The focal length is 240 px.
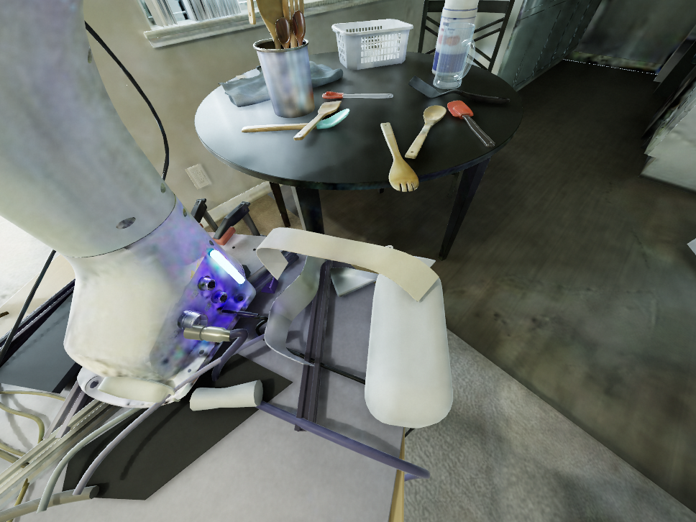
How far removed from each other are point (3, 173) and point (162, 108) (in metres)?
1.331

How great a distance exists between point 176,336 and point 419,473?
30.1cm

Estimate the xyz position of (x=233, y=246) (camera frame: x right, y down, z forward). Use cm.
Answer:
(-20.5, -2.4, 44.9)

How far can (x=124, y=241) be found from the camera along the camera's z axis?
22.8 cm

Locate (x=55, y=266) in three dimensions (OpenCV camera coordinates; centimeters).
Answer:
(-53.3, 1.1, 46.5)

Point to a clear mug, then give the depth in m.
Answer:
[461,32], 0.719 m

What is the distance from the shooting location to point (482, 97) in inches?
29.17

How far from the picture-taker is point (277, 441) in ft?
0.871

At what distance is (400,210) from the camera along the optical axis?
1.594 metres

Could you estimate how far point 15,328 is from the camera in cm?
31.8

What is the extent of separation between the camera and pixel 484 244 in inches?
54.13

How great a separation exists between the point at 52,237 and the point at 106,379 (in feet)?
0.505

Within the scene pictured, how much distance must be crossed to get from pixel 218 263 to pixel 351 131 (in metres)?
0.544

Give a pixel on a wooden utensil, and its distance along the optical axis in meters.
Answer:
(264, 1), 0.673 meters

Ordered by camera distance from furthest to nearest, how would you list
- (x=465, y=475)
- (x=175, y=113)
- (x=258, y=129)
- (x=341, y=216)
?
(x=341, y=216) → (x=175, y=113) → (x=465, y=475) → (x=258, y=129)

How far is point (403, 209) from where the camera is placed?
1597 millimetres

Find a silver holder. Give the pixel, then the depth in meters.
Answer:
(287,67), 0.653 meters

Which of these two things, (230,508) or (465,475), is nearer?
(230,508)

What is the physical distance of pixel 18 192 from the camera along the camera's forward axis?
0.175m

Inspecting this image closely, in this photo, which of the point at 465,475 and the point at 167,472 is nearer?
the point at 167,472

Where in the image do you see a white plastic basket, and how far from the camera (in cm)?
(346,49), 95.9 cm
